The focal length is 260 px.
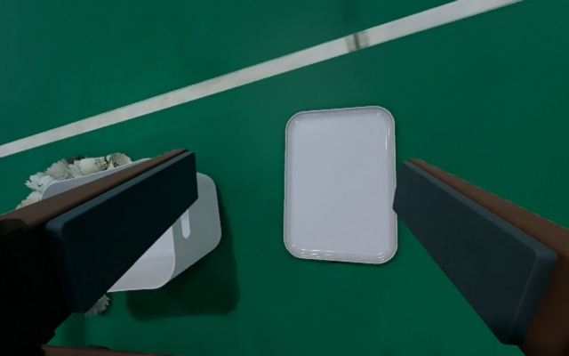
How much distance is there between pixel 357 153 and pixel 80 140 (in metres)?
0.836

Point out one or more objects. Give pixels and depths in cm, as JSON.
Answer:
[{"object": "white bin lid", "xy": [342, 207], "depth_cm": 57.7}]

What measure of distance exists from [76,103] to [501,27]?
115.1 centimetres

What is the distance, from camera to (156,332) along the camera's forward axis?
67.3 centimetres

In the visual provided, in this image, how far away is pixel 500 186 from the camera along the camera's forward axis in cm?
50.5

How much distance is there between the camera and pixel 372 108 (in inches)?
22.60

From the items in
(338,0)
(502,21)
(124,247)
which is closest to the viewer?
(124,247)

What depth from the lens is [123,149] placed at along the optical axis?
76.4 centimetres

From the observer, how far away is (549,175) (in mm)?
485

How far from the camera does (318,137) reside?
608 mm

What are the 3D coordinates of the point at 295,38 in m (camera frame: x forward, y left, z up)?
(0.652, -0.028, 0.348)

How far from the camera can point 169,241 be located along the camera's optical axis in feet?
2.254

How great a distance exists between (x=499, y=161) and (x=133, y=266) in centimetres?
83.7

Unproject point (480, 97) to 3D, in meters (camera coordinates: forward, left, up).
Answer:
(0.529, -0.398, 0.163)

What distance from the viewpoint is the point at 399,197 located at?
95mm

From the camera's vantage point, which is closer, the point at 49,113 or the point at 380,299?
the point at 380,299

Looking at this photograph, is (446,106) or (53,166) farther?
(53,166)

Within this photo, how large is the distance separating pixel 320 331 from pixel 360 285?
5.31 inches
